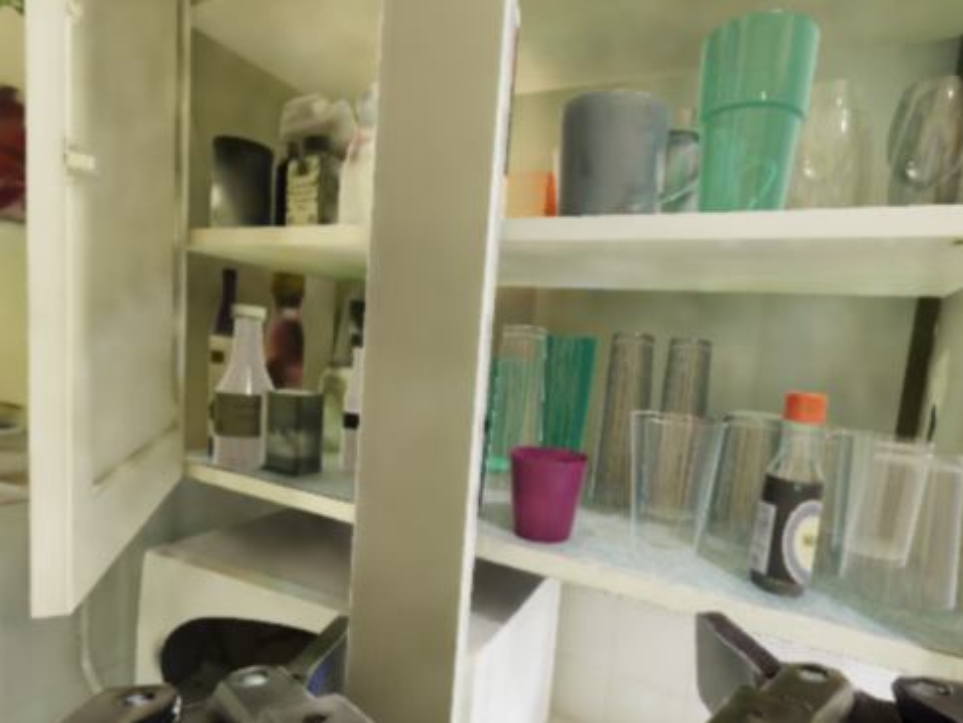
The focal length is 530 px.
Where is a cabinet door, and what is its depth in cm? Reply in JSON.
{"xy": [108, 54], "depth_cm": 40.0}
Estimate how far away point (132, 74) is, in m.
0.46
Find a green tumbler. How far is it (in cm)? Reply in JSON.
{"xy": [773, 46], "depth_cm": 38.4}
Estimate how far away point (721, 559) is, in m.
0.51
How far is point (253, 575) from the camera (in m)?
0.60
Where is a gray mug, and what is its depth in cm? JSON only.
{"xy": [600, 138], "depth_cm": 44.3}
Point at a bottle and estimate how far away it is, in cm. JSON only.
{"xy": [231, 432], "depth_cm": 67.6}
